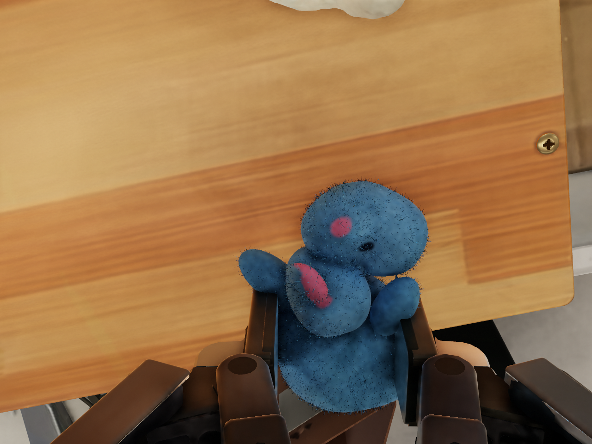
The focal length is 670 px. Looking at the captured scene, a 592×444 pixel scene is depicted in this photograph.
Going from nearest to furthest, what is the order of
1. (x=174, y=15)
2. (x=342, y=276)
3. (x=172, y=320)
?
(x=342, y=276) < (x=174, y=15) < (x=172, y=320)

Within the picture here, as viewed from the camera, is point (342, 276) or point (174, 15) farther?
point (174, 15)

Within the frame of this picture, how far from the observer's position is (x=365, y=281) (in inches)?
6.65

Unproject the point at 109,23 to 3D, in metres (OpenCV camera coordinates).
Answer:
(-0.054, -0.058, 0.196)

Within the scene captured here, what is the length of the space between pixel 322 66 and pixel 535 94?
66mm

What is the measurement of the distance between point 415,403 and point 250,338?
1.67 inches

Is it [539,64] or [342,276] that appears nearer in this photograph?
[342,276]

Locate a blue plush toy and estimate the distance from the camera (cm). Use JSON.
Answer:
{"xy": [360, 222], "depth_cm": 16.2}

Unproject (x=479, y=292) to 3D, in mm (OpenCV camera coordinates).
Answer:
(64, 25, 235)

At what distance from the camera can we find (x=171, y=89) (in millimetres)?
204

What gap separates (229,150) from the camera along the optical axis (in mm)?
212

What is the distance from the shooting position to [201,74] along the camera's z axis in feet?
0.663

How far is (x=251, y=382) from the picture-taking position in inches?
5.65

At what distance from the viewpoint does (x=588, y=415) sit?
13.2 cm

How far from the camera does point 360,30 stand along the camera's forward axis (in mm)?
198

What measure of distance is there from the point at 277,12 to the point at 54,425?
897 mm

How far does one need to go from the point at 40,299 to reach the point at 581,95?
23.6cm

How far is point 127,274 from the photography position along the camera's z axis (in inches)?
9.05
